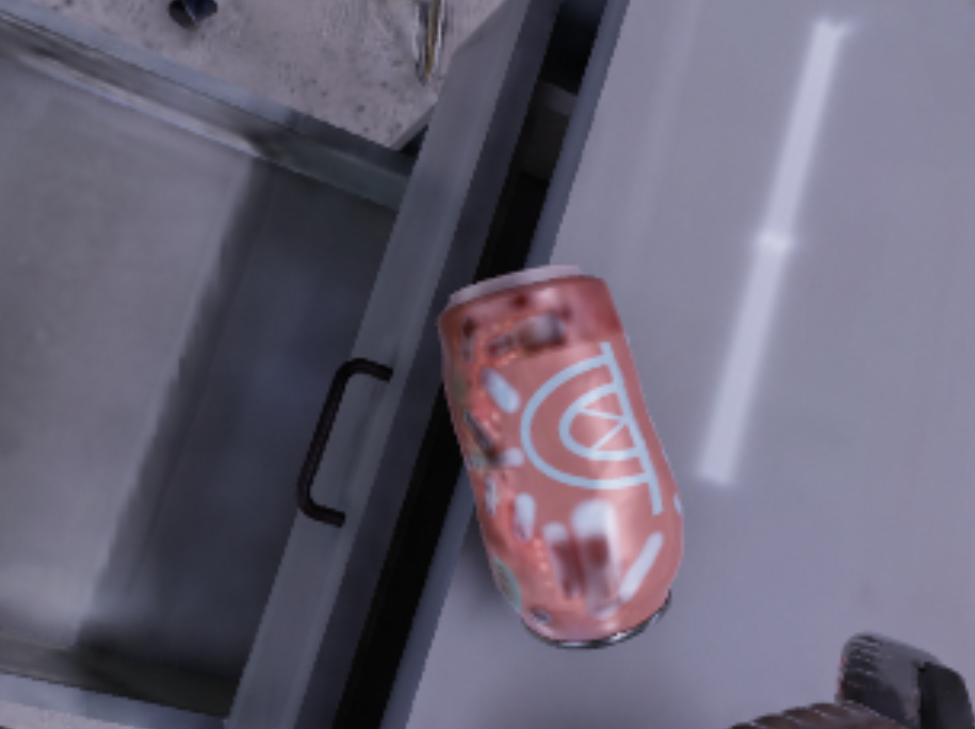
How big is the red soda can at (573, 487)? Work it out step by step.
Real span ≈ 12.3 cm
Opposite edges: (517, 271), (614, 642)
Span in the image = √((614 − 517)² + (642 − 271)²) = 383 px
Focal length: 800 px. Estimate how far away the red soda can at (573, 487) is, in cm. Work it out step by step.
Distance = focal length × real span / span in the image = 800 × 12.3 / 383 = 25.7 cm
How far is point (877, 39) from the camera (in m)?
0.387
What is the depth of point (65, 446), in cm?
71.6
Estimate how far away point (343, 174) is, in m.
0.770
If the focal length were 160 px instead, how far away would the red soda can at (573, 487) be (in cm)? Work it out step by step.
Distance = focal length × real span / span in the image = 160 × 12.3 / 383 = 5.1 cm
